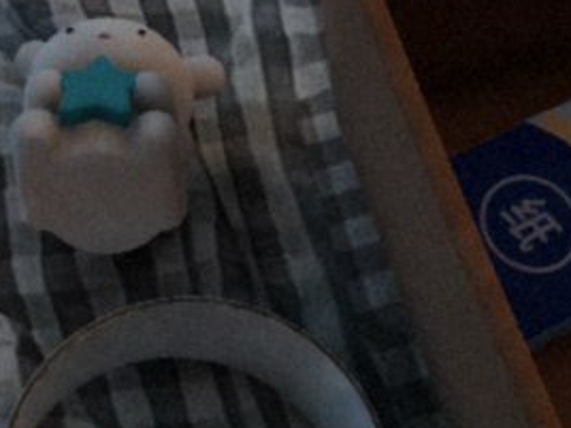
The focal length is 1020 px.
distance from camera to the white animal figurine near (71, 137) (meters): 0.25
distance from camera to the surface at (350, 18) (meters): 0.21
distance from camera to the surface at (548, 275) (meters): 0.26
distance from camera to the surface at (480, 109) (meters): 0.30
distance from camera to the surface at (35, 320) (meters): 0.28
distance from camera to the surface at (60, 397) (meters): 0.25
